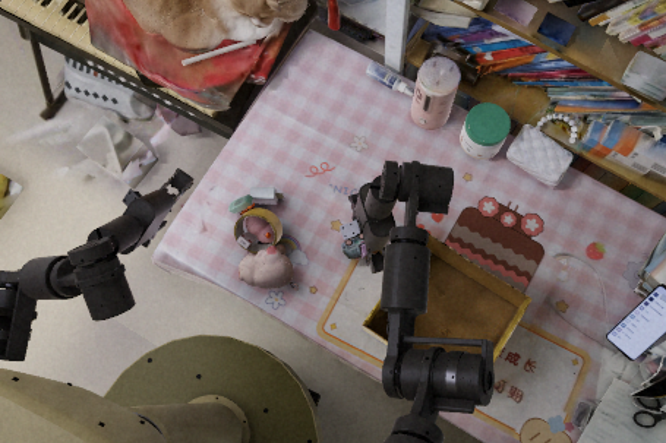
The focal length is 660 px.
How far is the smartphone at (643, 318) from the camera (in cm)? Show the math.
Real size ≈ 7.3 cm
Endpoints: (633, 307), (661, 337)
Size in pixels = √((661 − 633)² + (337 − 307)²) = 41 px
Distance = focal length × real size / size in pixels = 660 × 7.3 / 41 = 117.5 cm
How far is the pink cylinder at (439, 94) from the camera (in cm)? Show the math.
Real size ≈ 7.6 cm
Endpoints: (416, 88), (453, 98)
Size in pixels = √((453 − 416)² + (98 − 88)²) = 38 px
Distance = focal length × real size / size in pixels = 660 × 7.6 / 38 = 132.0 cm
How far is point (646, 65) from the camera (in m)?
1.060
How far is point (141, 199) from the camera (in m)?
1.026
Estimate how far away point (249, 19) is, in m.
1.349
